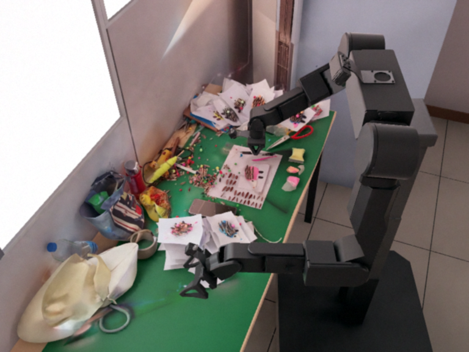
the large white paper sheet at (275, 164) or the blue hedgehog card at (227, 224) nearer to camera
The blue hedgehog card.
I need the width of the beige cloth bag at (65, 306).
About 0.6 ft.
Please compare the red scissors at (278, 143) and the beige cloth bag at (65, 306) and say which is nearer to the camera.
The beige cloth bag.
